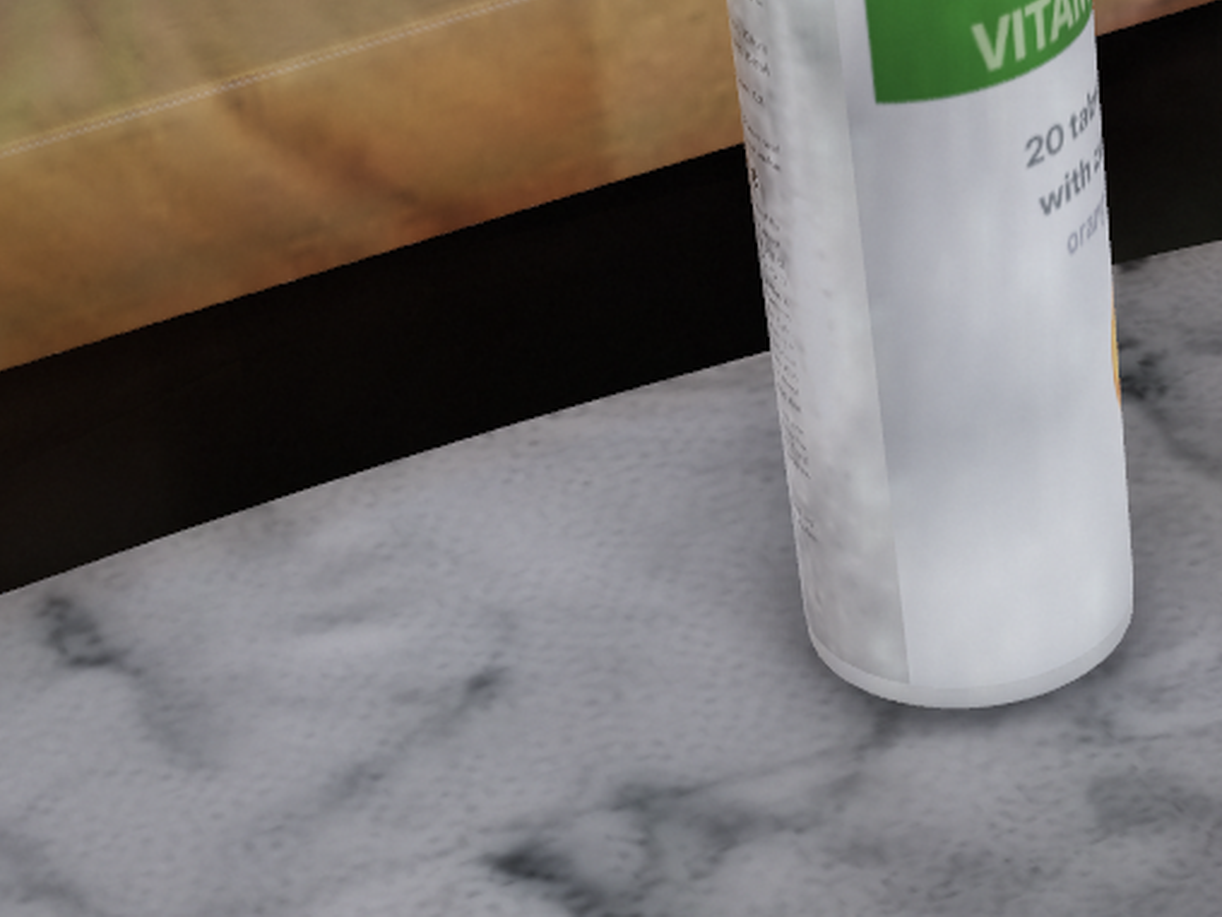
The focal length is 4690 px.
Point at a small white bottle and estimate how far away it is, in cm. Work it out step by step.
Position in the image: (999, 559)
Edge pixels: (760, 271), (1108, 234)
Apparent size = sqrt((1108 - 760)^2 + (271 - 234)^2) = 350 px
Physical size: about 2.8 cm
Distance = focal length * physical size / apparent size = 4690 * 2.8 / 350 = 37.5 cm
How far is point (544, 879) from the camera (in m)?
0.39
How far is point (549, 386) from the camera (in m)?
0.62
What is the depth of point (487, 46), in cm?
58.4
